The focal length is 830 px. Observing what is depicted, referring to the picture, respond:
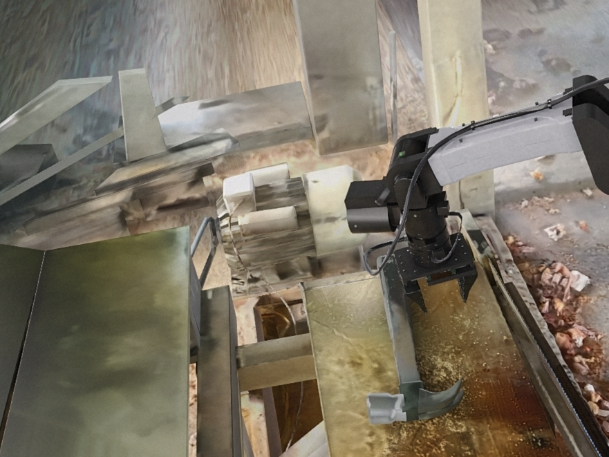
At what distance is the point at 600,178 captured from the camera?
38.04 inches

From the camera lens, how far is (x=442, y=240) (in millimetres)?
1124

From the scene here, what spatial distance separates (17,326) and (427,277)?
0.656 m

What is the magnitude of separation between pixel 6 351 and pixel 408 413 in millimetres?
619

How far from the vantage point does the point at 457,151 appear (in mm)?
1013

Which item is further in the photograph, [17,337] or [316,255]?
[316,255]

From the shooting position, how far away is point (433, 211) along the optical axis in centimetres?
108.9

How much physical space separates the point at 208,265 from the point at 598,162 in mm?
1539

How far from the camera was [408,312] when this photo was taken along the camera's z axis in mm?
1272

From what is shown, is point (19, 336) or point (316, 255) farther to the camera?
point (316, 255)

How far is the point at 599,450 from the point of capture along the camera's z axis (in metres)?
1.061

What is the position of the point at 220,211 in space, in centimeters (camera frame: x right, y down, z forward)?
(-24.9, -4.9, 243.1)

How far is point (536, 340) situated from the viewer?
123.2 cm

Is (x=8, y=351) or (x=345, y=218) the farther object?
(x=345, y=218)

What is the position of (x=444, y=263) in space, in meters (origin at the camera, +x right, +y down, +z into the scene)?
(0.194, 0.048, 1.145)

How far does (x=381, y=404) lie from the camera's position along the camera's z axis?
1136mm

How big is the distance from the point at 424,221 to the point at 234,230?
134.2cm

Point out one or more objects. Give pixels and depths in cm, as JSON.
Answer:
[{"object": "saw", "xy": [482, 252], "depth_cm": 138.0}]
